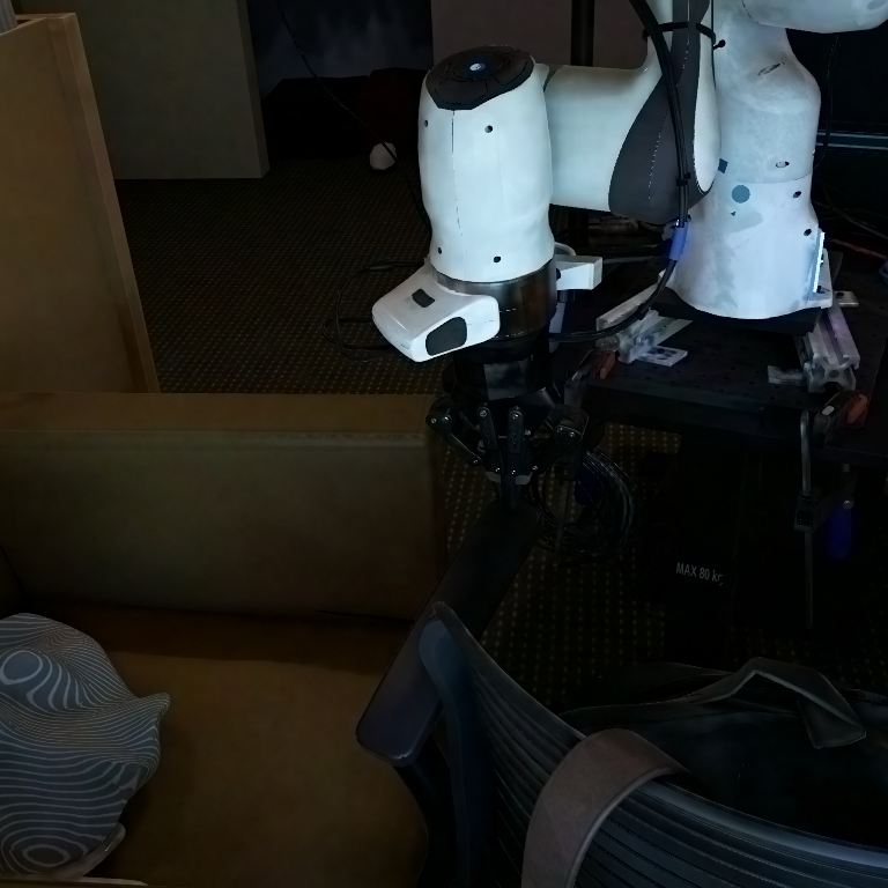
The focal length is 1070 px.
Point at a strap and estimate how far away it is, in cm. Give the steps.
Position in the image: (582, 792)
Edges: (525, 844), (670, 757)
Size in pixels = sqrt((670 - 525)^2 + (844 - 757)^2) = 169 px
Actual size: about 8.6 cm
Distance from the camera = focal length * actual size / size in pixels = 1070 * 8.6 / 169 = 54.4 cm
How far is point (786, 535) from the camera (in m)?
1.714
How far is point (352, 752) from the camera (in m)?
1.107
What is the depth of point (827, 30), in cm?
95.8
